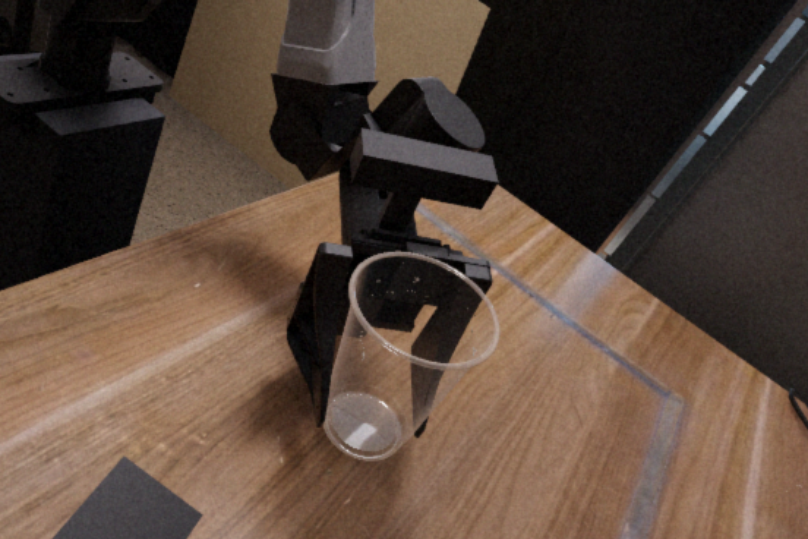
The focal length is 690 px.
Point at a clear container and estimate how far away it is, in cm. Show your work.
Position in the image: (420, 298)
Endpoints: (349, 310), (441, 400)
Size in the image = √((441 − 349)² + (400 − 310)²) = 129 px
Actual size ≈ 7.9 cm
Depth = focal length × actual size / size in the image = 690 × 7.9 / 129 = 42.3 cm
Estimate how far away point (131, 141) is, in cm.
74.8
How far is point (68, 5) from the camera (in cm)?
63.1
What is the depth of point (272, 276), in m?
0.630
